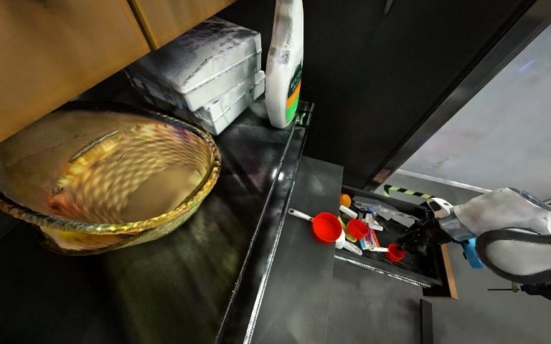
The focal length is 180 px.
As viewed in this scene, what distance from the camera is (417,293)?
3.974 feet

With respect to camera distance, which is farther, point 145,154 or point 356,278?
point 356,278

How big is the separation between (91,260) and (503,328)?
210.3 centimetres

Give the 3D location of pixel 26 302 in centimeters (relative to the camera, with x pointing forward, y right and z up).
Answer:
(20.2, -28.5, -15.0)

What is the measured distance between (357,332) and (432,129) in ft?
4.109

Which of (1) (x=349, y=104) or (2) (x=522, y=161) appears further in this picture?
(2) (x=522, y=161)

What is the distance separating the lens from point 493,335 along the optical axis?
1102 millimetres

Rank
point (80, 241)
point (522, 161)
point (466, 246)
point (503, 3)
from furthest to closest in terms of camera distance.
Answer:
point (522, 161) → point (466, 246) → point (503, 3) → point (80, 241)

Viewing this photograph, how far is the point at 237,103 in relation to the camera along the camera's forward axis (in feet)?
1.232

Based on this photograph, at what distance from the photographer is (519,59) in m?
0.763

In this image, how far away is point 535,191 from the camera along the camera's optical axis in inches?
49.75

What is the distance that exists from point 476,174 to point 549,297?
3.278 ft

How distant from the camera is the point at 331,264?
0.521 m

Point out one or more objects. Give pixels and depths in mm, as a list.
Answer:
- large dark panel (493, 66): 358 mm
- white spray bottle (291, 49): 273 mm
- small red measuring cup (394, 254): 666 mm
- open drawer (440, 283): 565 mm

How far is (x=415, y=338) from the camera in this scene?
1.079 m

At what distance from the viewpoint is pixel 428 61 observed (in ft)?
1.257

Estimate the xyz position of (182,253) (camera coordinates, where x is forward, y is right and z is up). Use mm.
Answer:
(240, -126, -110)

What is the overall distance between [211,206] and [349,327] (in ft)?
4.408
